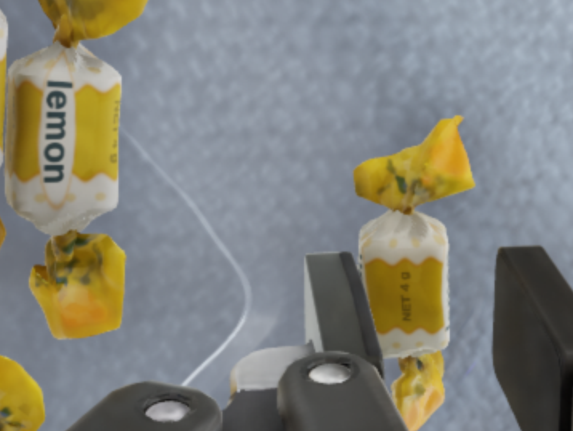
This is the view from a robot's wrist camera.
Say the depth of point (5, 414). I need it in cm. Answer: about 15.9 cm
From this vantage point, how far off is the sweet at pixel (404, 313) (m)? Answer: about 0.180 m
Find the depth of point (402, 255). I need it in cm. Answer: about 17.6 cm
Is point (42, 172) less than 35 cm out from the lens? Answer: yep
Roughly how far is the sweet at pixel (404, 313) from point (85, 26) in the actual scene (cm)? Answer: about 7.1 cm
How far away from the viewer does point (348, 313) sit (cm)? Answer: about 14.7 cm
